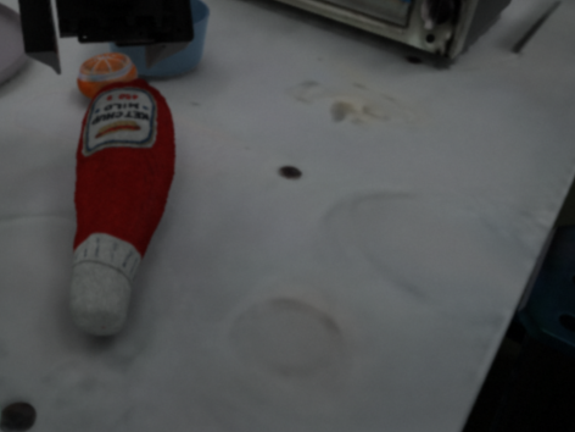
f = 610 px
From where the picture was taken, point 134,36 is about 428 mm away.
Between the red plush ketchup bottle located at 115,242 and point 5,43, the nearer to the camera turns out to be the red plush ketchup bottle located at 115,242.
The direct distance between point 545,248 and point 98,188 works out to 346 mm.
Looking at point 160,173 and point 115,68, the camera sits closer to point 160,173.
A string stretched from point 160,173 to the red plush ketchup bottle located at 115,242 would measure 75 mm.
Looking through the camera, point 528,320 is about 433 mm away.
